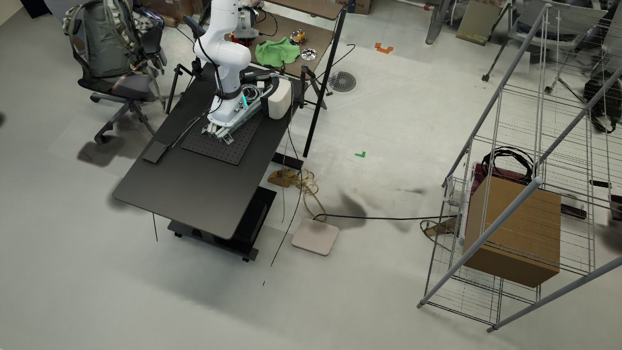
The distance from the camera to the cream-white curved block at (x=280, y=106) is 2.04 metres.
The spot at pixel (x=228, y=324) sits 2.27 metres from the camera.
Looking through the camera, the spot at pixel (x=28, y=101) is about 3.11 metres away.
Comparing the spot at pixel (x=65, y=285) and the spot at pixel (x=48, y=132), the smaller distance from the camera belongs to the spot at pixel (x=65, y=285).
The green cloth at (x=288, y=49) has a depth from the camera of 2.42 metres.
